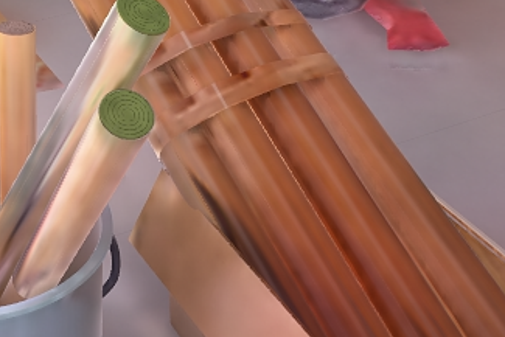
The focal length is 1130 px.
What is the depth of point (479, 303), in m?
1.513
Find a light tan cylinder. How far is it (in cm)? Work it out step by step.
Pixel: (100, 170)
Endpoints: (53, 192), (99, 216)
Size in the image = sqrt((99 - 53)**2 + (216 - 192)**2) = 52 px
True size ~ 6.0 cm
Depth = focal length * true size / size in the image = 1130 * 6.0 / 52 = 130.4 cm
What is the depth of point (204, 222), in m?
1.622
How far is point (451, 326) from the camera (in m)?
1.513
